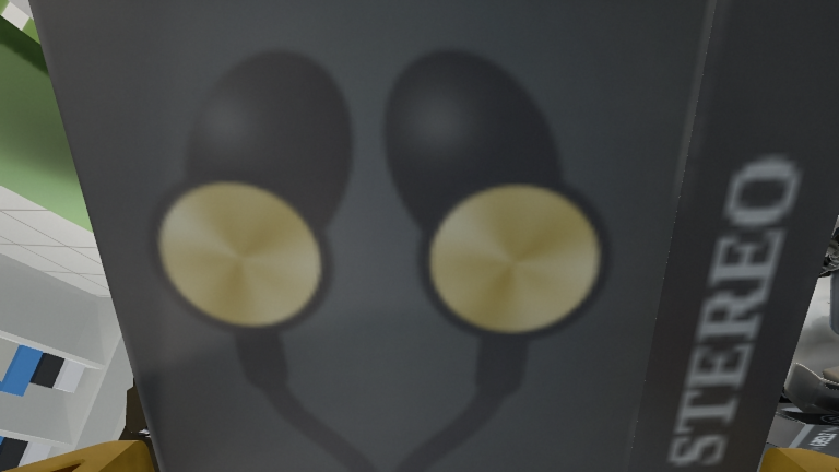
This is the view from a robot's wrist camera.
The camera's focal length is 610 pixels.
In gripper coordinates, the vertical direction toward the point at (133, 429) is down.
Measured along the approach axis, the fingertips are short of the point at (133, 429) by 0.220 meters.
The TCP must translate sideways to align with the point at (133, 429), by 0.197 meters to the left.
